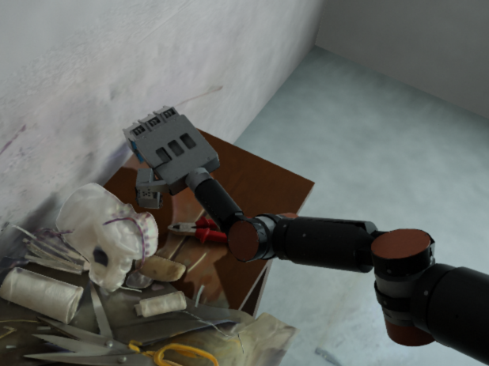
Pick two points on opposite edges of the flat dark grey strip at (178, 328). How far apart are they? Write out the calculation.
Actual size: about 20.4 cm
Edges: (115, 340), (240, 317)
Size in pixels = sqrt((240 - 115)^2 + (340 - 317)^2) = 127 px
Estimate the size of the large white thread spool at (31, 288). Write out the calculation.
Actual size: about 11.8 cm
Edges: (5, 277), (77, 307)
Size in pixels = sqrt((77 - 5)^2 + (307 - 277)^2) = 78 px
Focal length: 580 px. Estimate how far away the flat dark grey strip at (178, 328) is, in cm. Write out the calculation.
Distance from the camera = focal length * actual size / size in pixels = 580 * 20.4 / 127 = 93.2 cm
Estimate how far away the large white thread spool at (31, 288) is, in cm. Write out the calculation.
Distance from the camera = focal length * actual size / size in pixels = 580 * 11.8 / 78 = 87.7 cm
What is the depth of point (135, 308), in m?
0.951
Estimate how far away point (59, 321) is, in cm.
93.4
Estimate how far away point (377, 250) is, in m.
0.821
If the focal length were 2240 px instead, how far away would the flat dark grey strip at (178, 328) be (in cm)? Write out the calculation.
Distance from the camera = focal length * actual size / size in pixels = 2240 * 20.4 / 127 = 359.8 cm
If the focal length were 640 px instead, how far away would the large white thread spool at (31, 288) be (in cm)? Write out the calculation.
Distance from the camera = focal length * actual size / size in pixels = 640 * 11.8 / 78 = 96.8 cm
